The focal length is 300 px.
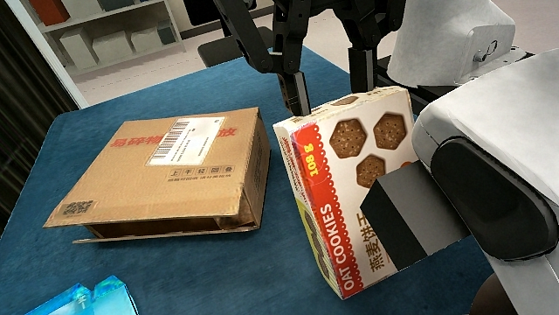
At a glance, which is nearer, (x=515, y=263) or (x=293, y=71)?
(x=515, y=263)

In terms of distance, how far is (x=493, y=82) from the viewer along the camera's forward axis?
0.078m

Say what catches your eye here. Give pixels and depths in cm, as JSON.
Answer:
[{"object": "brown cardboard box", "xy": [210, 154], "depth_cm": 34.0}]

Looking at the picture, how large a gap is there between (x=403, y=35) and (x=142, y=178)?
1.426 feet

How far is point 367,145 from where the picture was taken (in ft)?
0.738

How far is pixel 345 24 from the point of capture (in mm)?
220

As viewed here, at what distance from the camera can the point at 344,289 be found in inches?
9.56

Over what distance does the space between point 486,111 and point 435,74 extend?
455mm

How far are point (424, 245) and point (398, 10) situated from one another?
0.185m

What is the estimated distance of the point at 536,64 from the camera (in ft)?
0.264

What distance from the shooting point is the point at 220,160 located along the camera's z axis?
0.329m

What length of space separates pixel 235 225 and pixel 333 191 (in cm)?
13.7

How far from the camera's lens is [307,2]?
180 millimetres

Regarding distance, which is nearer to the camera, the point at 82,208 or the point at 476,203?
the point at 476,203

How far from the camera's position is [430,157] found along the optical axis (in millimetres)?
85

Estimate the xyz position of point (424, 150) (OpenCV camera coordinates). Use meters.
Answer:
(0.042, -0.002, 0.086)

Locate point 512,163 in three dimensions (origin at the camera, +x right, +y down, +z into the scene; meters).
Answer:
(0.048, 0.001, 0.061)

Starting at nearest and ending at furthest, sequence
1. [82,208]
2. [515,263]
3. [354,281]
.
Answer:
[515,263], [354,281], [82,208]
